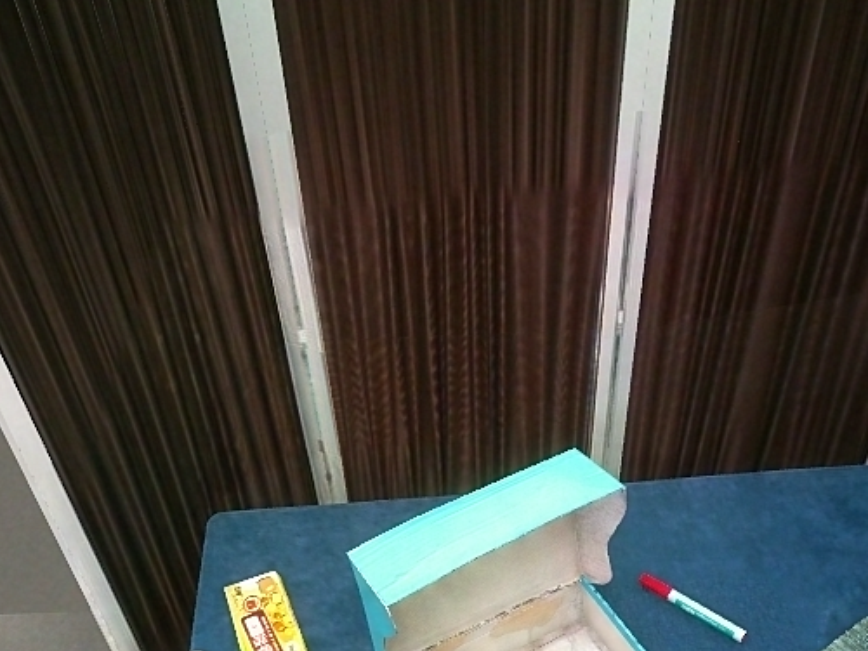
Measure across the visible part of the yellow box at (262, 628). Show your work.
Real span ≈ 7.9 cm
Edges: (237, 637), (294, 618)
Span in the image = √((294 − 237)² + (637 − 618)²) = 60 px
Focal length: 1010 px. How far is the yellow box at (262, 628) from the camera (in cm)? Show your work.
Depth = focal length × real span / span in the image = 1010 × 7.9 / 60 = 133.0 cm
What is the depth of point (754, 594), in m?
1.293
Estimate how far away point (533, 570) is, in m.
1.199
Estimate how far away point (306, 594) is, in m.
1.389
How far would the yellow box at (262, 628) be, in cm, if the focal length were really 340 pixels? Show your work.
Depth = focal length × real span / span in the image = 340 × 7.9 / 60 = 44.8 cm
